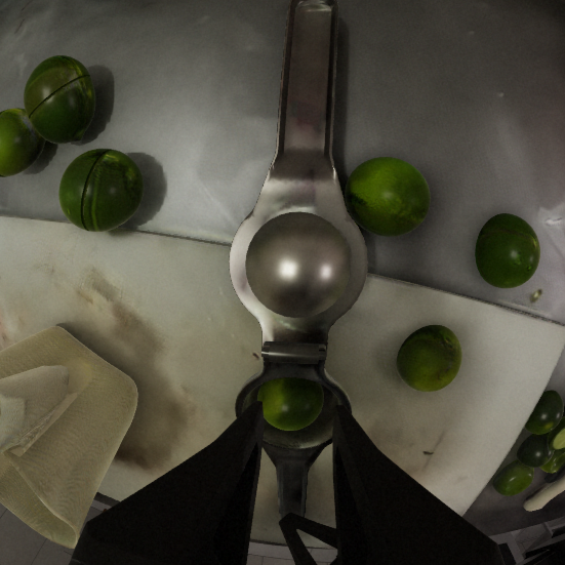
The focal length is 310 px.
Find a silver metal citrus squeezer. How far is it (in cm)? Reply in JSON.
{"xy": [323, 257], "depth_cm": 12.7}
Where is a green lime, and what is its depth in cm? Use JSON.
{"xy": [378, 189], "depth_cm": 14.7}
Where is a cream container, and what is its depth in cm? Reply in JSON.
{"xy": [33, 462], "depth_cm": 9.3}
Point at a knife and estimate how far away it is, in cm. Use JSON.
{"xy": [547, 495], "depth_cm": 25.3}
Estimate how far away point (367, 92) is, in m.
0.15
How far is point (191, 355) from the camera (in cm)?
19.2
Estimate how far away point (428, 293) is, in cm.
17.9
